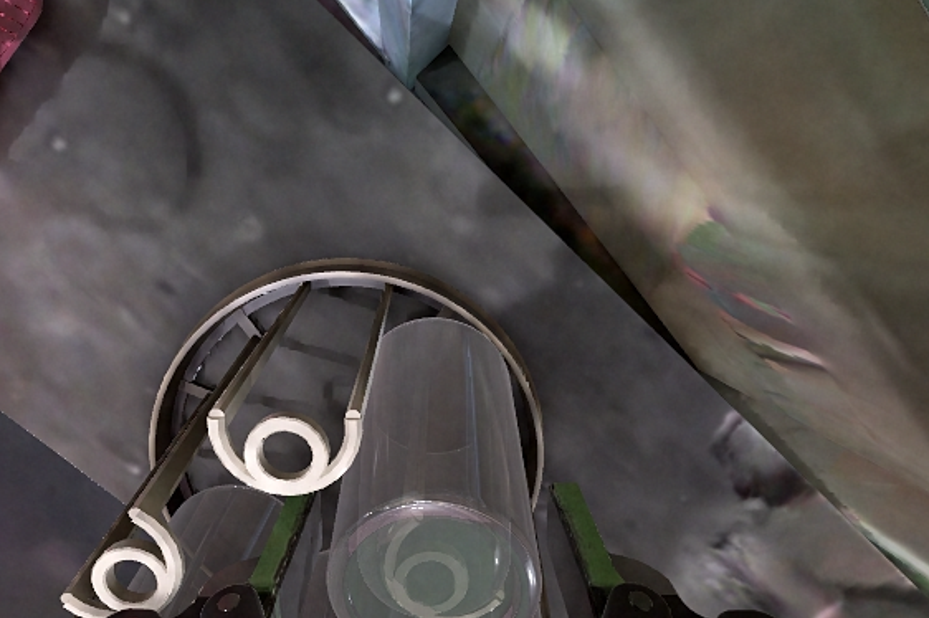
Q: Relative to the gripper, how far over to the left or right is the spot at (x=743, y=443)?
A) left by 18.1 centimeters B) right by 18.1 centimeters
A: B
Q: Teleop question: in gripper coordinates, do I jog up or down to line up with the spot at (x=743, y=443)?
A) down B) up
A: A
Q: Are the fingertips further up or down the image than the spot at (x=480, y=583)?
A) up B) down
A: A
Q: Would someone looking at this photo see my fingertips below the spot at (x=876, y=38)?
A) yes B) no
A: A
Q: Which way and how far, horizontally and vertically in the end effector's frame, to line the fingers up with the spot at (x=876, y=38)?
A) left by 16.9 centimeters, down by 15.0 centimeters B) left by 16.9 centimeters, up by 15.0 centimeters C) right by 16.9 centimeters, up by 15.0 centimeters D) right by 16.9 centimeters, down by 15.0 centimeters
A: C
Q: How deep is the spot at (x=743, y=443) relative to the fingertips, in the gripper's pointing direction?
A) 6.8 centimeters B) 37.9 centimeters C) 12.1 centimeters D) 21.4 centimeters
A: C
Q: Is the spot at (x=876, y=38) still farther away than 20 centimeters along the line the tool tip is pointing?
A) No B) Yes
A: A
